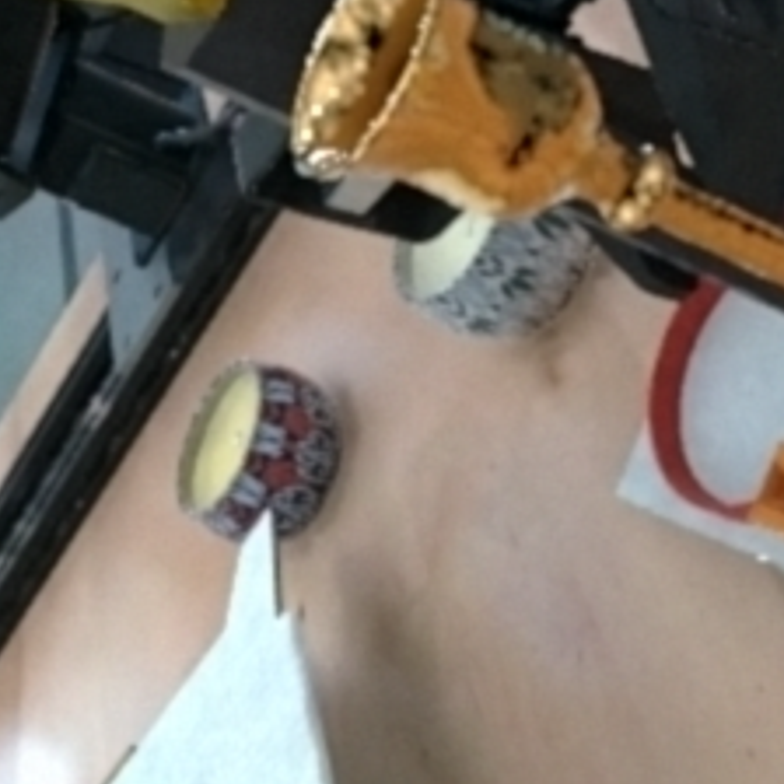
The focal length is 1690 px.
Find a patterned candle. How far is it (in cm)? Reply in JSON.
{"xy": [274, 449], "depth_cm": 54.6}
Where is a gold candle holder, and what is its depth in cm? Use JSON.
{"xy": [533, 124], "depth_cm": 20.3}
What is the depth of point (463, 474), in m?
0.492
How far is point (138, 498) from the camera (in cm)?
72.0
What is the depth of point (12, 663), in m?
0.787
